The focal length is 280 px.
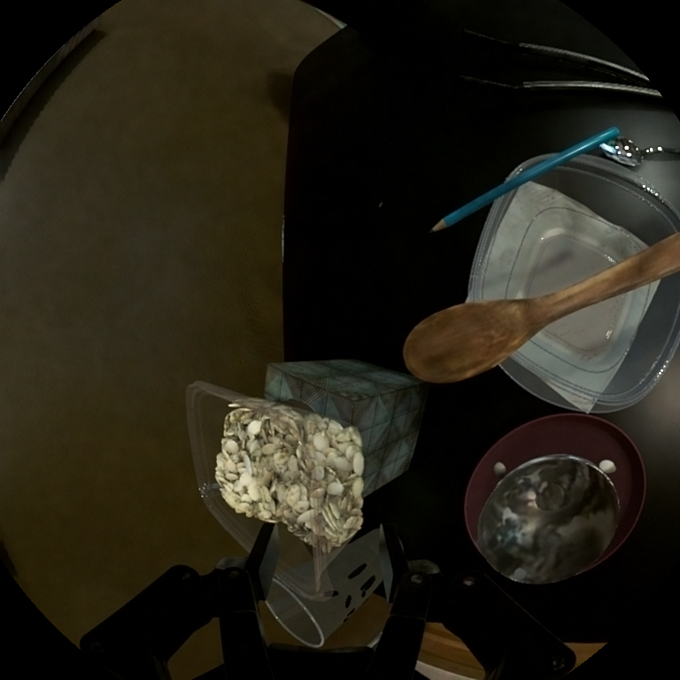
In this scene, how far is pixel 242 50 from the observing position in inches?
14.83

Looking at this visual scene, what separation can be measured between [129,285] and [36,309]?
0.431 ft

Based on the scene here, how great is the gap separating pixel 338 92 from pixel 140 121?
1.181ft

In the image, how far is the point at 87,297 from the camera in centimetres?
23.4

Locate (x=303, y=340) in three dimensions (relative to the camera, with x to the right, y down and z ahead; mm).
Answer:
(-56, 1, 424)

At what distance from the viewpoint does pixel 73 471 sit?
7.67 inches

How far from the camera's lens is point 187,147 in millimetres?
325

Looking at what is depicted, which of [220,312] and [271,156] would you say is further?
[271,156]

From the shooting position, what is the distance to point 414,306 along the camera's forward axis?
29.9 cm

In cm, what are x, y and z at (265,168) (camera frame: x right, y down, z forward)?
(-14.0, -32.1, 44.2)

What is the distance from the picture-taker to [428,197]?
0.28m

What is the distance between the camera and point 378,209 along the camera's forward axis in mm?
332

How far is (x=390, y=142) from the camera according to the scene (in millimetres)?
315

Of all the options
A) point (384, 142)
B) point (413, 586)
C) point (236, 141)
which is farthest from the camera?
point (236, 141)

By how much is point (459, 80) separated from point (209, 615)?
44.9 centimetres

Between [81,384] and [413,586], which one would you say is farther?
[81,384]

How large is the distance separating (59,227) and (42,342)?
0.461 ft
